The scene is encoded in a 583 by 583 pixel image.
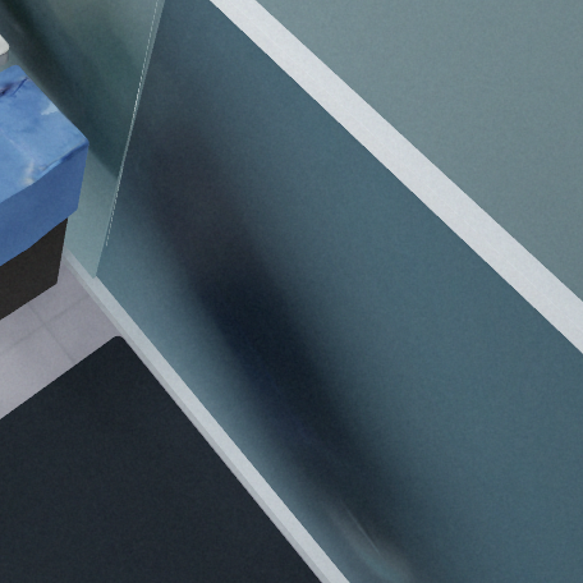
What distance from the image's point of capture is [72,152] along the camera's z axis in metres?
1.598

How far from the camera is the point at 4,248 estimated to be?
5.498 feet

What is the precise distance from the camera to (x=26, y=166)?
1545mm

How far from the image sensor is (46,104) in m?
1.629

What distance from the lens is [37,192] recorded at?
5.193 feet

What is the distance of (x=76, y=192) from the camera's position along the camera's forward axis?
5.806ft

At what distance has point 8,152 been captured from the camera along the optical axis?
5.066 ft

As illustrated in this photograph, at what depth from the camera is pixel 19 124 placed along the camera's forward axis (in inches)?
62.37
